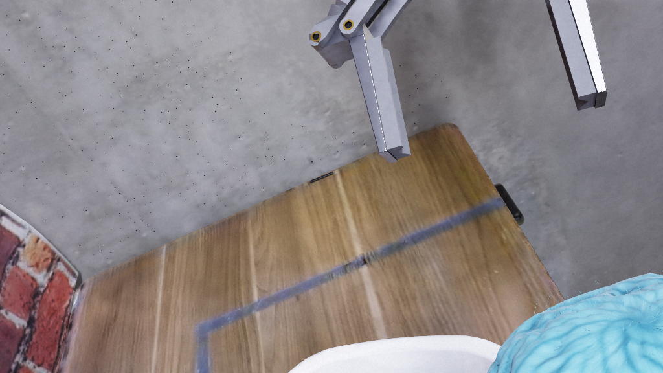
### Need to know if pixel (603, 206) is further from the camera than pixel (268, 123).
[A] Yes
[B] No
A

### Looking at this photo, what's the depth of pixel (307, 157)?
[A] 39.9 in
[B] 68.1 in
A

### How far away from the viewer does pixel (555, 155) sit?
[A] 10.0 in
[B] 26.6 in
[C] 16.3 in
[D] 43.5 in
D

